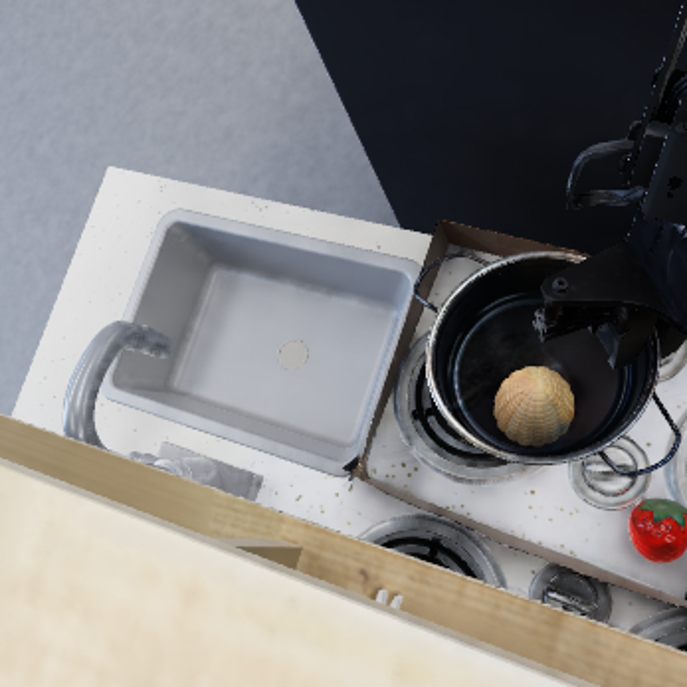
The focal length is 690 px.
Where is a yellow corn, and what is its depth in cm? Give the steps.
Position in the image: (523, 408)
Opposite edges: (495, 405), (574, 405)
Apparent span = 574 − 495 = 79 px
Physical span ≈ 3.3 cm
Distance from the camera = focal length × physical span / apparent span = 690 × 3.3 / 79 = 28.8 cm
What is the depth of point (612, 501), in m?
0.48
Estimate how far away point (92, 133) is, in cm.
146.2
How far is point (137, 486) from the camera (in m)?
0.33
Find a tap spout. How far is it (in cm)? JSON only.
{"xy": [133, 335], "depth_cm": 45.2}
